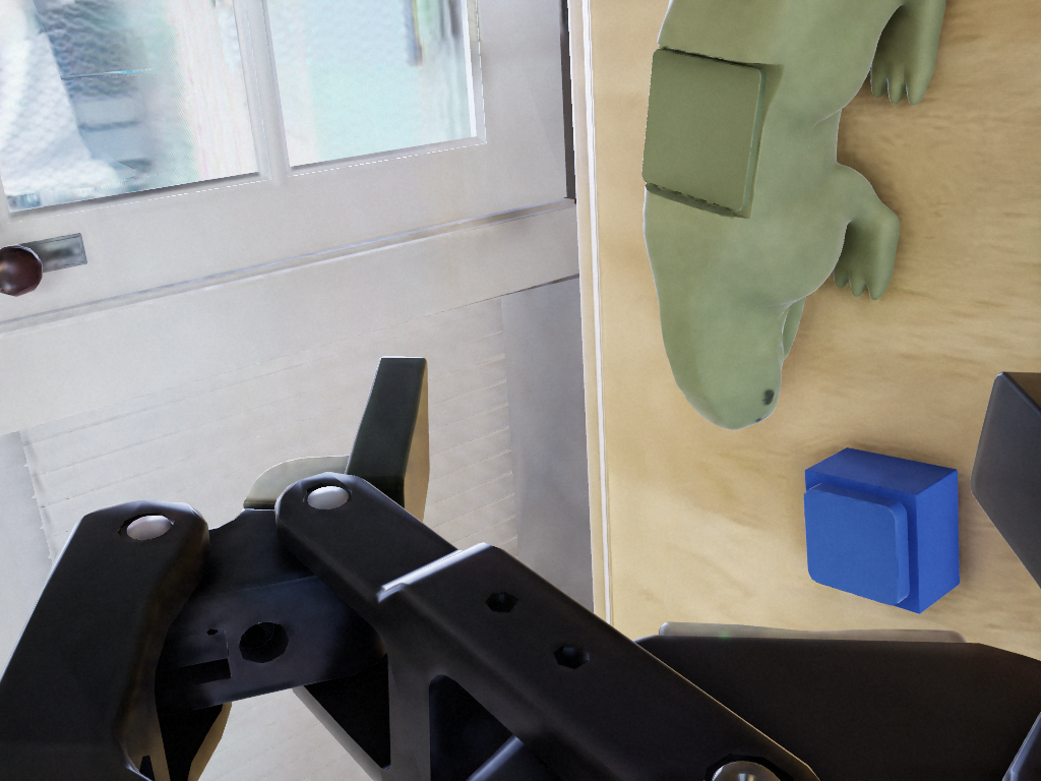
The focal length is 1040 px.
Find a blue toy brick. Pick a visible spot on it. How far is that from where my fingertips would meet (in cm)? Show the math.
Where the fingertips would meet: pixel (691, 381), depth ≈ 17.2 cm
Blue toy brick: pixel (855, 532), depth ≈ 25.7 cm
Ahead = object depth − fingertip depth = 25.7 − 17.2 = 8.5 cm
Right of the fingertips ≈ 5.5 cm
Down from the fingertips ≈ 3.7 cm
Straight-line distance = √(ahead² + right² + down²) = √(8.5² + 5.5² + 3.7²) = 10.8 cm
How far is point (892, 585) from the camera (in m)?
0.253
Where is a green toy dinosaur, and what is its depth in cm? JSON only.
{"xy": [772, 73], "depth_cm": 20.9}
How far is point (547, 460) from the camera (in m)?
1.748
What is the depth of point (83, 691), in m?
0.086
